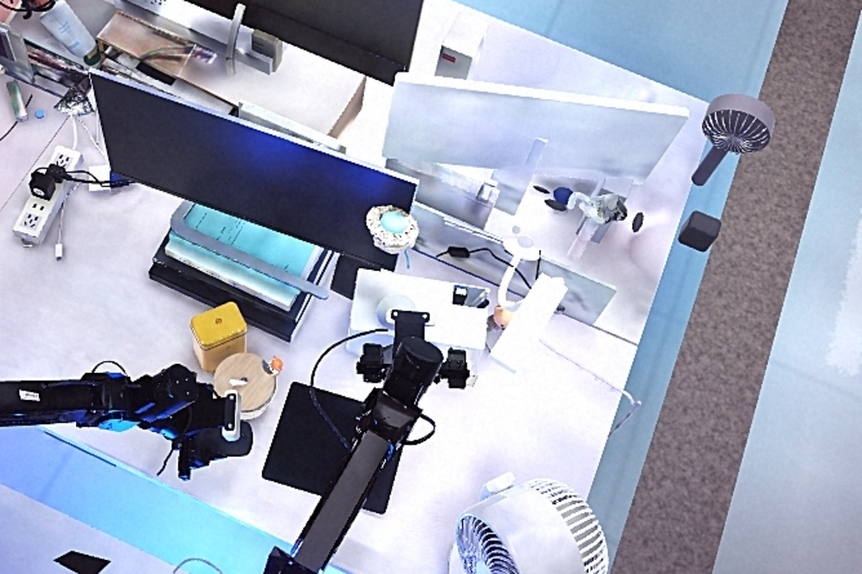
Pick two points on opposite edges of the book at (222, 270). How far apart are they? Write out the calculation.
Physical size ≈ 24.9 cm
Opposite edges: (166, 245), (293, 303)
Size in pixels = √((293 − 166)² + (303 − 245)²) = 140 px
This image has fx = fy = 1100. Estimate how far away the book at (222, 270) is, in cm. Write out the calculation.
Depth = focal length × physical size / size in pixels = 1100 × 24.9 / 140 = 195.6 cm
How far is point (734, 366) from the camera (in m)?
2.831
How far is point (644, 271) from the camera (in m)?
2.091
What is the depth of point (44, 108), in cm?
214.5
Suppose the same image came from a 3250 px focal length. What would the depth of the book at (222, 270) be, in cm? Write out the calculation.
Depth = focal length × physical size / size in pixels = 3250 × 24.9 / 140 = 578.0 cm
